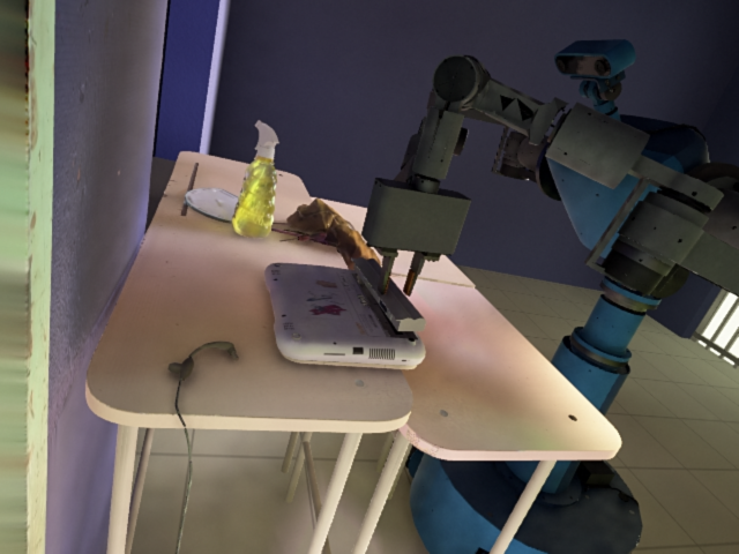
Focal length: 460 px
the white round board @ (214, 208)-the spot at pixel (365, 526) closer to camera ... spot at pixel (365, 526)
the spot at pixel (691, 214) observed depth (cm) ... 51
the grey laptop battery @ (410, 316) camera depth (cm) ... 63
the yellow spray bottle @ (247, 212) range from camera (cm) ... 90
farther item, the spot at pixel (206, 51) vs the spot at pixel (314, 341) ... spot at pixel (206, 51)
